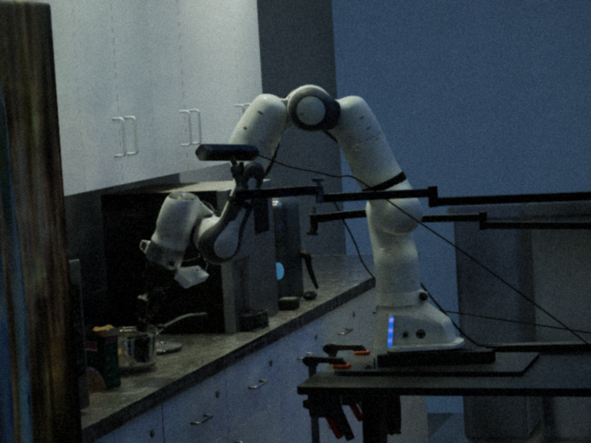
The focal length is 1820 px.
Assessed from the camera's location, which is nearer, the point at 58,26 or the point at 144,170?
the point at 58,26

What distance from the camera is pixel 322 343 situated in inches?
226.71

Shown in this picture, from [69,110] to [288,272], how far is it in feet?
4.254

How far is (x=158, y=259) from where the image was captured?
4.395 meters

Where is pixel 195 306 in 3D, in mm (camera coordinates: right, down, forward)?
(-284, 243, 5201)

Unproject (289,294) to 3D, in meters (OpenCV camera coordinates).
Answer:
(-0.018, 0.230, 5.694)

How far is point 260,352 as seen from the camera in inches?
202.19

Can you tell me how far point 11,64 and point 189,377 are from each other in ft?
5.304

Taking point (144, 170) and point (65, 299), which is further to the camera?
point (144, 170)

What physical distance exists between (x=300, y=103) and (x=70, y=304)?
1.205 m

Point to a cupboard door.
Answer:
[129, 38]

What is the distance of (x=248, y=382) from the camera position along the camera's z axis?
5.025 m

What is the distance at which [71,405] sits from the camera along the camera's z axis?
3.263 metres

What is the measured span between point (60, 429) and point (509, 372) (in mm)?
1404

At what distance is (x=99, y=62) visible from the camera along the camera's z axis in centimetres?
480.0

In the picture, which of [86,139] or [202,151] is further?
[86,139]

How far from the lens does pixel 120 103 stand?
4.932m

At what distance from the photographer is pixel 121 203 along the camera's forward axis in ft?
17.179
